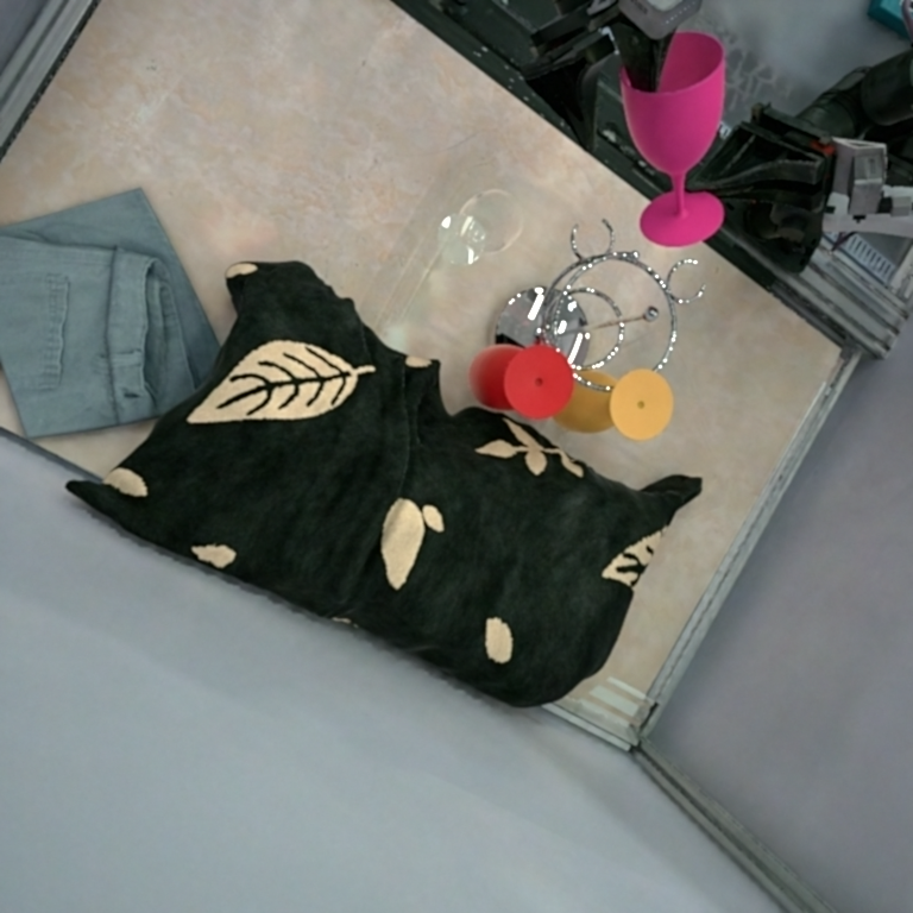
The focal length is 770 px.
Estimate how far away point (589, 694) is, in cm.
116.2
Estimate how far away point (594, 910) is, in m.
0.574
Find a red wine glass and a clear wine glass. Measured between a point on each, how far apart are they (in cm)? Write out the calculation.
Red wine glass: at (492, 383), depth ≈ 90.2 cm
Clear wine glass: at (504, 218), depth ≈ 94.5 cm
Offset across the image ≈ 20.8 cm
Depth offset = 94.5 - 90.2 = 4.3 cm
Straight-line distance = √(offset across the image² + depth offset²) = √(20.8² + 4.3²) = 21.2 cm
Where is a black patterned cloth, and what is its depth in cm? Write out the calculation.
Pixel: (288, 442)
Edge pixels: (197, 387), (625, 618)
Size in the image = √((625 - 197)² + (618 - 387)²) = 486 px
Actual size ≈ 57.3 cm
Distance from the camera = focal length · actual size / size in the image = 770 · 57.3 / 486 = 90.8 cm
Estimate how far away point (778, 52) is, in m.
1.124
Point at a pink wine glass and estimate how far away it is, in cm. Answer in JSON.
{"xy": [685, 104], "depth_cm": 61.3}
